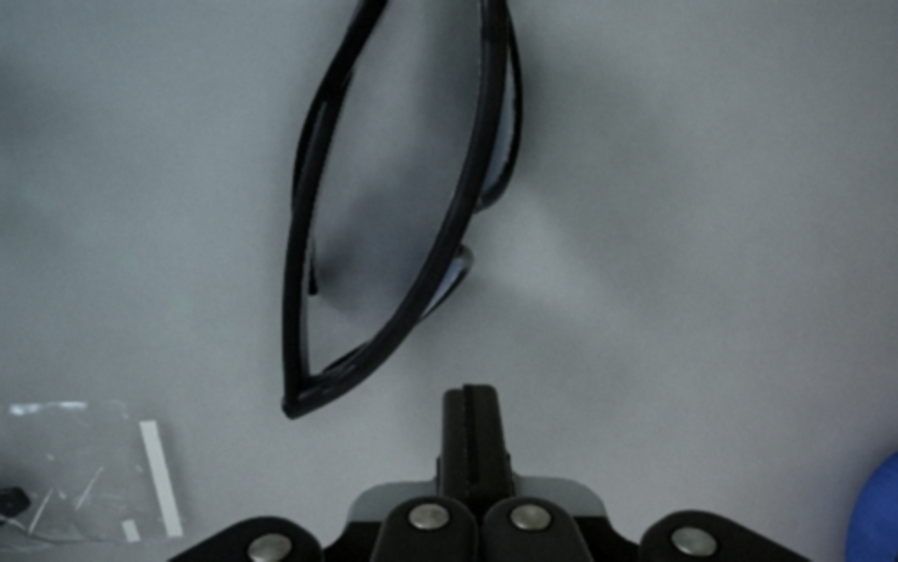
(1) The clear bag seen at x=69, y=497 - up or down from the gripper axis in the wrist image? Return JSON.
Solution: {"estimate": "down"}
(2) The spot at x=765, y=192 - up or down from the gripper axis in the wrist image? Return JSON.
Solution: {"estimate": "up"}
(3) The black sunglasses seen at x=502, y=137 - up or down from the gripper axis in the wrist image? Return JSON.
Solution: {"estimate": "up"}
(4) What advance is still needed to bring the fingertips level with the clear bag seen at x=69, y=497 (centimeters)? Return JSON.
Solution: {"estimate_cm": 7.7}
(5) what sideways move puts the gripper in line with the clear bag seen at x=69, y=497 (centimeters)? Return JSON. Count left as positive.
Solution: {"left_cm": 12.5}
(6) Give the along-axis distance from the fingertip plane to the black sunglasses seen at x=502, y=137. Answer in centimeters. Return JSON.
Solution: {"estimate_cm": 6.7}
(7) What's the left-right separation from the fingertips to the black sunglasses seen at x=502, y=137 (centimeters)? Return JSON. Use signs: + is left.
Solution: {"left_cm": -1.0}
(8) To get my fingers lined up with the spot at x=634, y=364, which way and how far do I move sideways (centimeters)? Return JSON. Count left as positive.
Solution: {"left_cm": -5.6}
